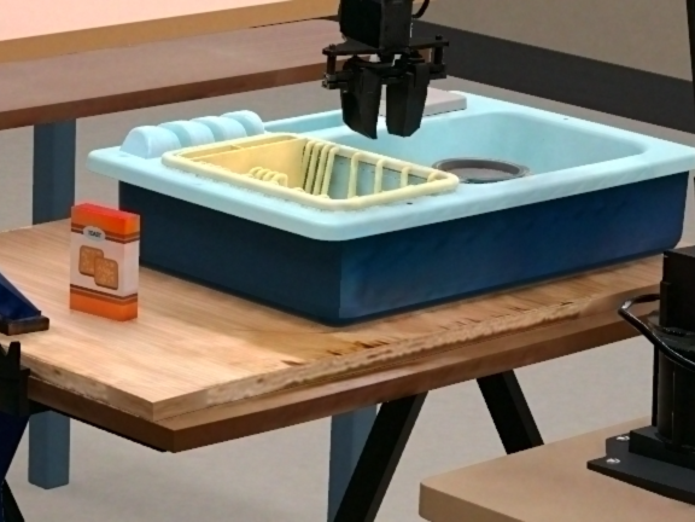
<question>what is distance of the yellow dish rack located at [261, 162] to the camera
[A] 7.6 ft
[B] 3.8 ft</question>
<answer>A</answer>
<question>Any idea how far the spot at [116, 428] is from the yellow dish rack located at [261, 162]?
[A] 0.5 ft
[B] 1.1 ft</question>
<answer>B</answer>
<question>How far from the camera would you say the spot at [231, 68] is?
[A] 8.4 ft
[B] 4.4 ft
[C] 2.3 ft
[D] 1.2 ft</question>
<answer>A</answer>
